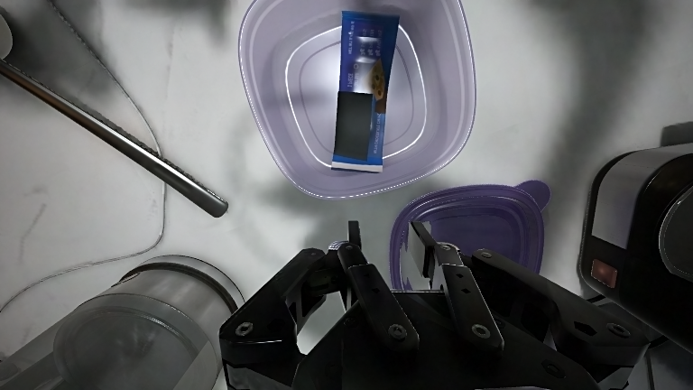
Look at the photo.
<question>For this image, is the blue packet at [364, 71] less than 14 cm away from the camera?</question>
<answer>No.</answer>
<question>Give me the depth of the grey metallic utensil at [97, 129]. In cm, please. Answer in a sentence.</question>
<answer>In this image, the depth of the grey metallic utensil at [97, 129] is roughly 21.8 cm.</answer>
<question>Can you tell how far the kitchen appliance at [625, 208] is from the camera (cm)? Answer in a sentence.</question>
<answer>The kitchen appliance at [625, 208] appears at a camera distance of 21.4 cm.</answer>
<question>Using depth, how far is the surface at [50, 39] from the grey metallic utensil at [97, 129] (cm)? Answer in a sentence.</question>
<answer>The straight-line distance between the surface at [50, 39] and the grey metallic utensil at [97, 129] is 9.3 cm.</answer>
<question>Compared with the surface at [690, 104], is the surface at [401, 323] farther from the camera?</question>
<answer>No.</answer>
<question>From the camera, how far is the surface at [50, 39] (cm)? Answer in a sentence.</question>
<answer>Relative to the camera, the surface at [50, 39] sits at a depth of 21.7 cm.</answer>
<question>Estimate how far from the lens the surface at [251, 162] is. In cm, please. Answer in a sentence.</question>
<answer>The distance between the lens and the surface at [251, 162] is 24.5 cm.</answer>
